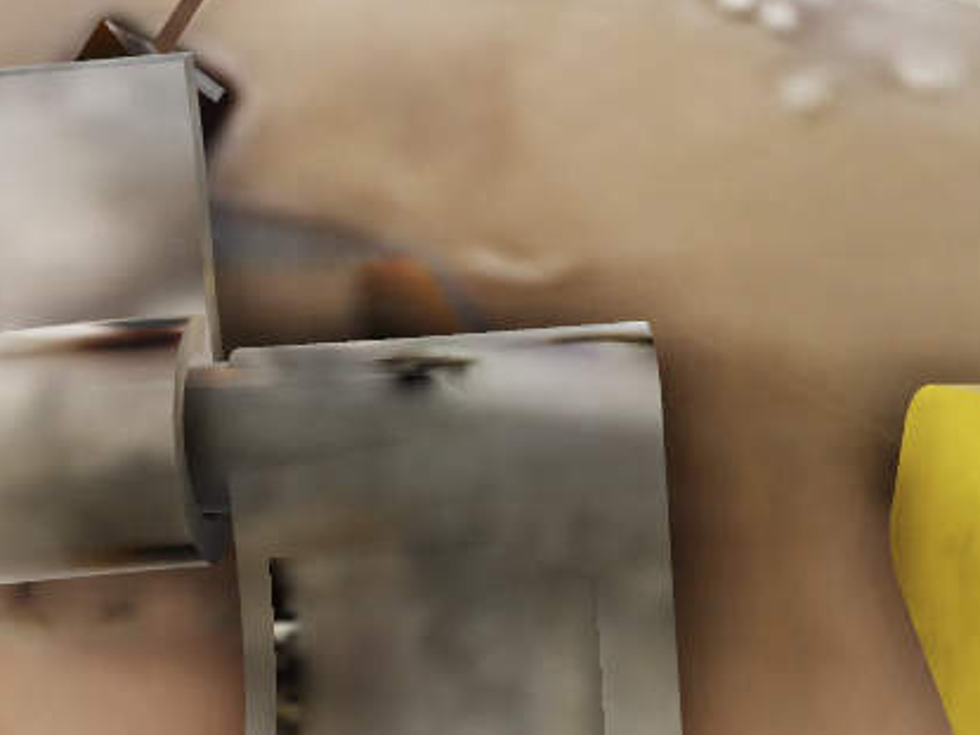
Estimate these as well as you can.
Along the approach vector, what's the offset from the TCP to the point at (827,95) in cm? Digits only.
2.1
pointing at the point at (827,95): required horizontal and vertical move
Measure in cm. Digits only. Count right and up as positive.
3.7, 2.3
